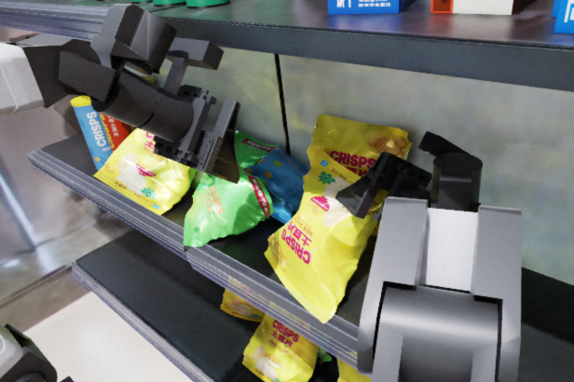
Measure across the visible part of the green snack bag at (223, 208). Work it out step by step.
Real size: about 18.9 cm
Opposite edges: (183, 232), (264, 185)
Size in the image = sqrt((264 - 183)^2 + (232 - 185)^2) = 94 px
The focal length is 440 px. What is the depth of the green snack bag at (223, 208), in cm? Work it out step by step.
Depth = focal length * real size / size in the image = 440 * 18.9 / 94 = 88.5 cm
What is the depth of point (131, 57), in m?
0.48
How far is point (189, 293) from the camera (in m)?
1.41
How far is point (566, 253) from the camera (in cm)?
68.9
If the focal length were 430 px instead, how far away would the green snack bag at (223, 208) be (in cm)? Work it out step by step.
Depth = focal length * real size / size in the image = 430 * 18.9 / 94 = 86.5 cm
